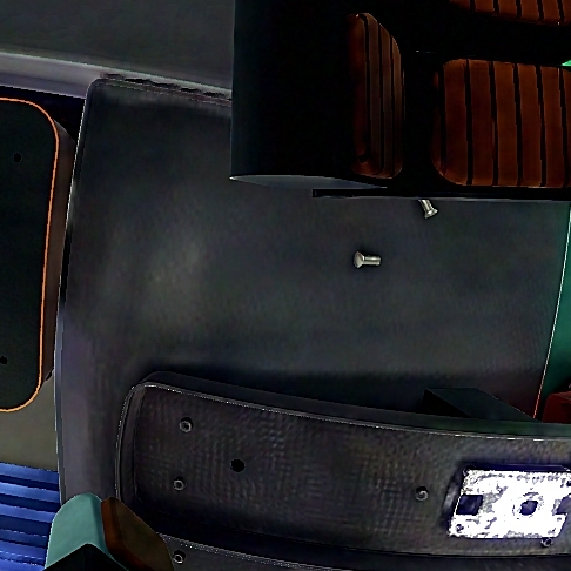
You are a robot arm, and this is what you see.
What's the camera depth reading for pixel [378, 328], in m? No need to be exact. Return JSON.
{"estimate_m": 0.24}
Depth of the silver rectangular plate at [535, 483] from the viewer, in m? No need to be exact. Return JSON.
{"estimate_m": 0.19}
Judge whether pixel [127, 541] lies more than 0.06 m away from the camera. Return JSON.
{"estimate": true}
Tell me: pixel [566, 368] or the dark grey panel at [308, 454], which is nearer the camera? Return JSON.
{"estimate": "dark grey panel at [308, 454]"}
